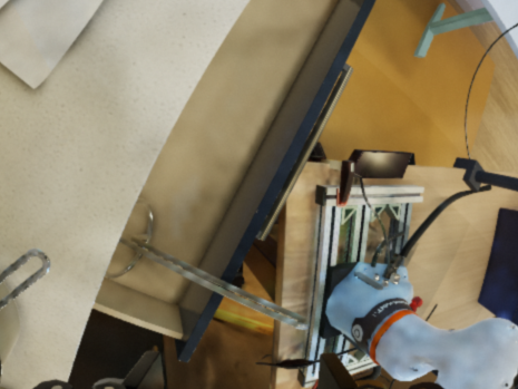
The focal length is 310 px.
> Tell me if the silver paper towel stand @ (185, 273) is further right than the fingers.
Nope.
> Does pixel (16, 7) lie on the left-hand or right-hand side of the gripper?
Left.
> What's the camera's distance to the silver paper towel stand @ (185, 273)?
0.429 m.
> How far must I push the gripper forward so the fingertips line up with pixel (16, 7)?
0.102 m.
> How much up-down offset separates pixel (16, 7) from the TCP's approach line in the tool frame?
0.333 m up.
